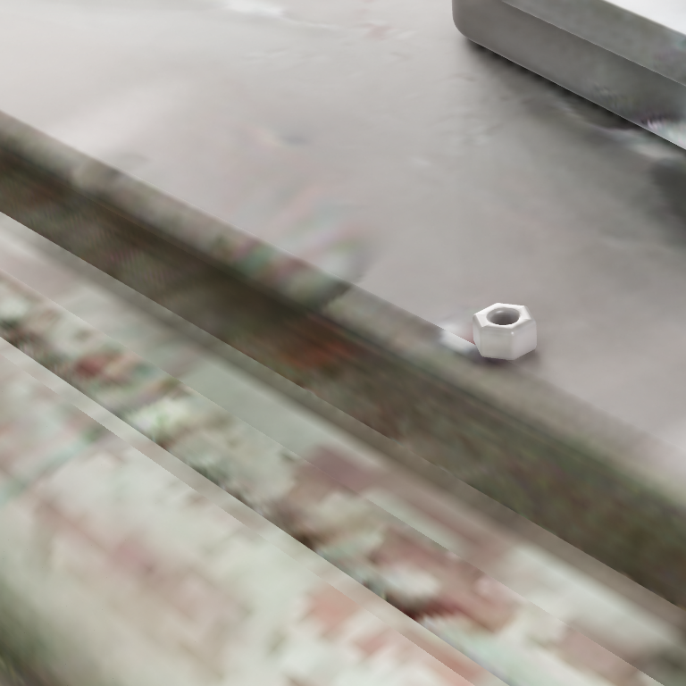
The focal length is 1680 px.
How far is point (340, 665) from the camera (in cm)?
26.1
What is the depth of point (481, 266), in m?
0.299
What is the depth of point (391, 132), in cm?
35.4
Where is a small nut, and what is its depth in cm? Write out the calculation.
Location: (502, 337)
Endpoints: (473, 331), (536, 331)
Apparent span = 536 − 473 = 63 px
Real span ≈ 1.0 cm
Distance from the camera = focal length × real span / apparent span = 1680 × 1.0 / 63 = 26.7 cm
